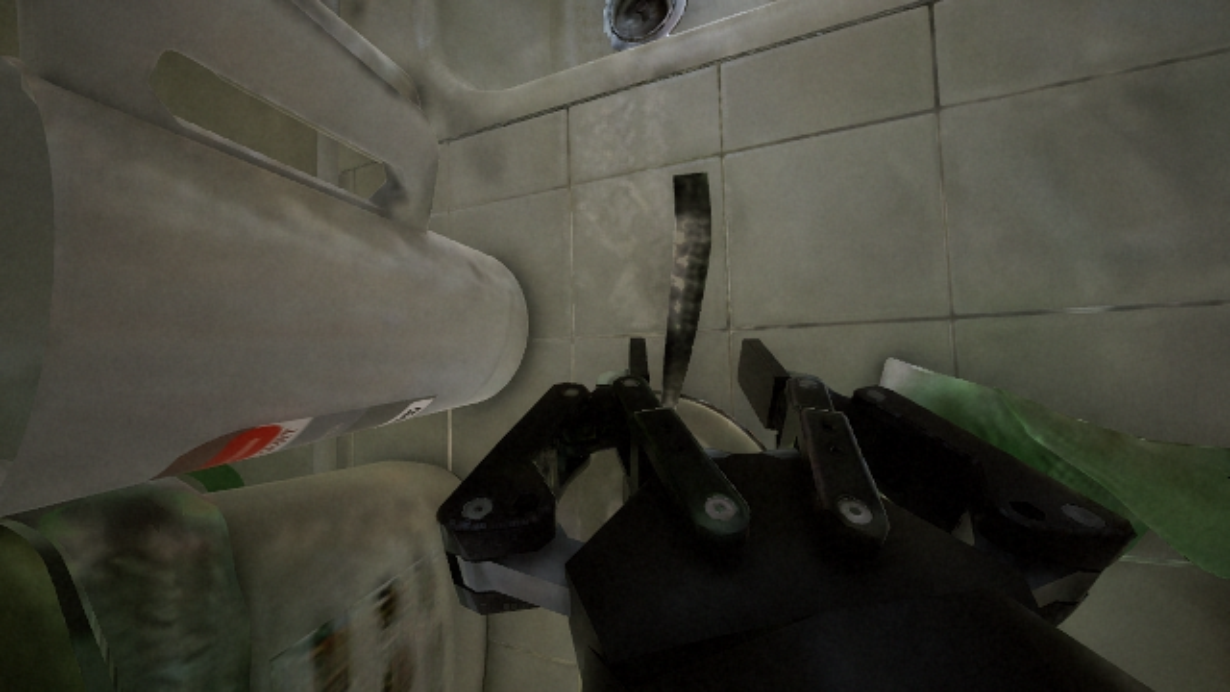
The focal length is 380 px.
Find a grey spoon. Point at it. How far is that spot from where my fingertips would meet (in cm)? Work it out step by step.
Where the fingertips would meet: pixel (692, 357), depth ≈ 17.1 cm
Grey spoon: pixel (685, 327), depth ≈ 16.6 cm
Forward = object depth − fingertip depth = 16.6 − 17.1 = -0.5 cm
Right of the fingertips ≈ -0.4 cm
Down from the fingertips ≈ -1.3 cm
Total distance = √(forward² + right² + down²) = √((-0.5)² + (-0.4)² + (-1.3)²) = 1.4 cm
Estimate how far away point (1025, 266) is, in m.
0.186
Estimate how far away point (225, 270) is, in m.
0.115
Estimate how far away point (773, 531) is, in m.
0.075
